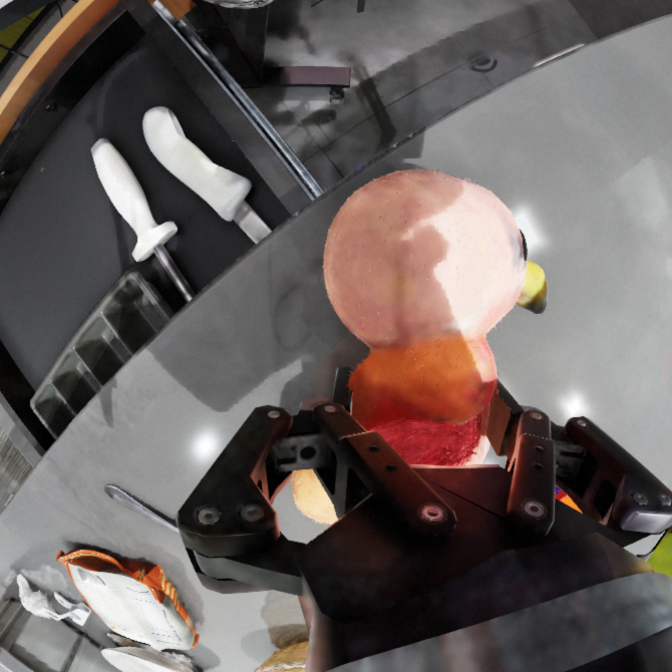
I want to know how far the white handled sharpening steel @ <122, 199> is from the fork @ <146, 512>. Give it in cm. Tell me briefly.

Best guess: 27.9 centimetres.

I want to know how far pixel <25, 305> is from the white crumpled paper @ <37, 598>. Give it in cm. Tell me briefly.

Best guess: 48.1 centimetres.

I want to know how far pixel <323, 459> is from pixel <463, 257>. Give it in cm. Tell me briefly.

Best guess: 8.2 centimetres.

